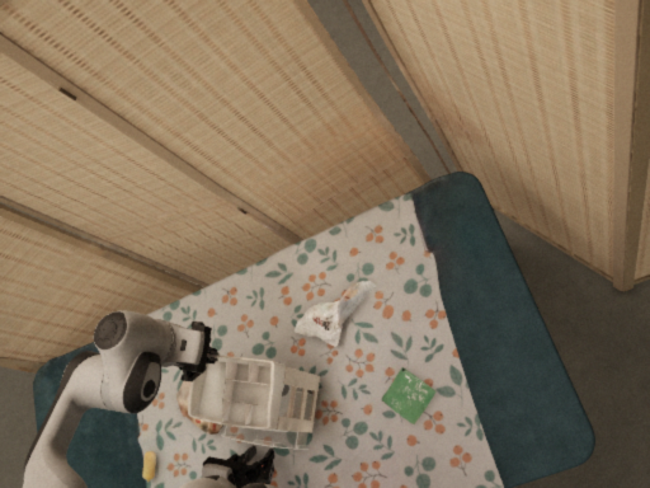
<question>Is the camera closer to the green tea bag packet at x=410, y=397 than to the spot at pixel x=607, y=146?</question>
<answer>No</answer>
<question>Work out how far the spot at pixel x=404, y=46 is from the green tea bag packet at x=410, y=397. Use feet. Answer in a sentence.</question>
<answer>As the crow flies, the spot at pixel x=404, y=46 to the green tea bag packet at x=410, y=397 is 2.6 feet.</answer>
<question>I want to know how far the spot at pixel x=325, y=286 is from the camera. Use feet. Answer in a sentence.</question>
<answer>The photo places the spot at pixel x=325, y=286 at a depth of 5.4 feet.</answer>
<question>the spot at pixel x=52, y=189 further than 7 feet from cam</question>
<answer>No</answer>
<question>Is the distance from the camera to the spot at pixel x=272, y=343 smaller than the distance from the camera to the spot at pixel x=505, y=440?</question>
<answer>No</answer>
